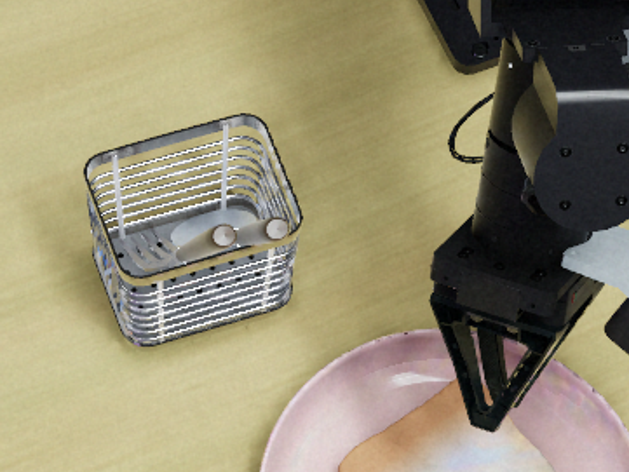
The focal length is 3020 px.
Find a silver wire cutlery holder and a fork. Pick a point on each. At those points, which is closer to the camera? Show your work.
Silver wire cutlery holder: at (192, 300), depth: about 166.4 cm
Fork: at (202, 242), depth: about 150.5 cm
Comparison: 150.5 < 166.4
Closer: fork
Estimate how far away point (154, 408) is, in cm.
164.5
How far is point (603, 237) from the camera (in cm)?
148.5
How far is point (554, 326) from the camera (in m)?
1.470
